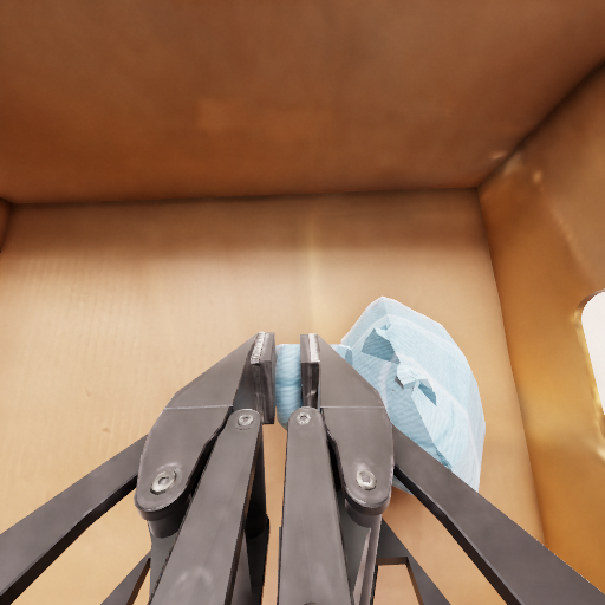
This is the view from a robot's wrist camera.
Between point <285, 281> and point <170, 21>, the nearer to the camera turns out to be point <170, 21>.
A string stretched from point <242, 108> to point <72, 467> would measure 22 centimeters.
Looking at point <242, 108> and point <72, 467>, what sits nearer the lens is point <242, 108>.
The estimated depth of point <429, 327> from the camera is 10 centimeters.
